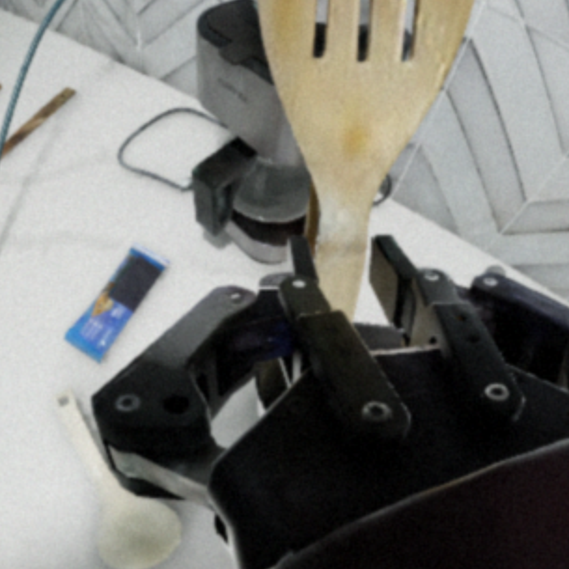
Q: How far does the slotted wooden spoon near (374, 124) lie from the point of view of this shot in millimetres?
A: Approx. 124 millimetres
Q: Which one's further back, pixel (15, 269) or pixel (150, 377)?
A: Pixel (15, 269)
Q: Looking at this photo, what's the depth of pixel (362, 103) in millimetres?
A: Approx. 119 millimetres
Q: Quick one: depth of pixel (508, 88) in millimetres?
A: Approx. 342 millimetres
